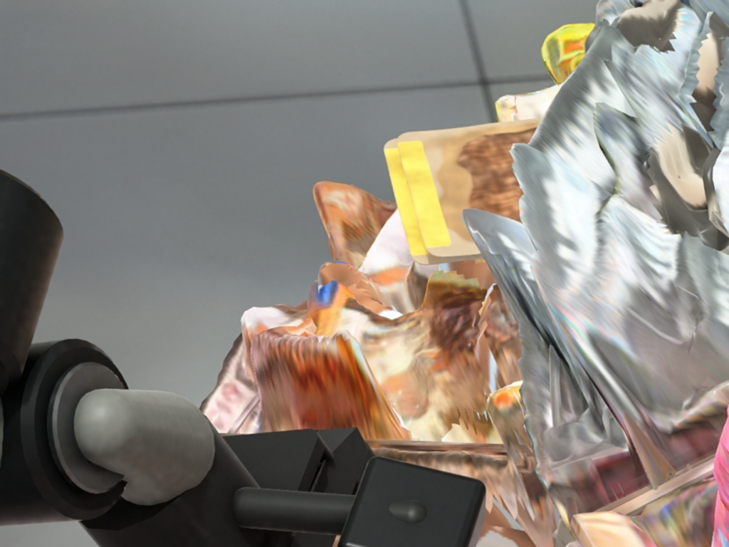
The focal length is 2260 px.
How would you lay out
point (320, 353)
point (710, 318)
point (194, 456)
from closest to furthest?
1. point (710, 318)
2. point (194, 456)
3. point (320, 353)

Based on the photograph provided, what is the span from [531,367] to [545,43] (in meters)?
0.474

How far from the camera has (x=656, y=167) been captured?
25.24 inches

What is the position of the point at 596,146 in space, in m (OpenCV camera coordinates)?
(0.070, -0.039, 0.686)

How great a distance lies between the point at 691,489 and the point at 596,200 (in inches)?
3.65

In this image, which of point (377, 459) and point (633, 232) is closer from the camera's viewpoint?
point (633, 232)

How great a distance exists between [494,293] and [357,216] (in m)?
0.130

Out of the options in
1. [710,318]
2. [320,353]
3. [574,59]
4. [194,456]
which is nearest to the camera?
[710,318]

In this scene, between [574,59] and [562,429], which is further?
[574,59]

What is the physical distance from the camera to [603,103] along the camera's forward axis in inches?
25.26

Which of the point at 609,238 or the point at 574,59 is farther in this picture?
the point at 574,59

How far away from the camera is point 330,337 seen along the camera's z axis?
0.881m

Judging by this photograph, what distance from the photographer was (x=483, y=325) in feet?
2.938

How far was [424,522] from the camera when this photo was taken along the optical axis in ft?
2.461

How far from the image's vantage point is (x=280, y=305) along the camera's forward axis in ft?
3.199

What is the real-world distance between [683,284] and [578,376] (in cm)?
4.2

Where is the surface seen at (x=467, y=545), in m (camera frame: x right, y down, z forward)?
(0.034, 0.090, 0.747)

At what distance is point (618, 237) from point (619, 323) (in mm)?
29

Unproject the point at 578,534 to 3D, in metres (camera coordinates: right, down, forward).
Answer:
(0.053, 0.065, 0.561)

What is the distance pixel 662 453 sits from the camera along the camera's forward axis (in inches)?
23.46

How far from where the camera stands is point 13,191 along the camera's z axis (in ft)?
2.277

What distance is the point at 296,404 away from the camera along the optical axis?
90.7 cm
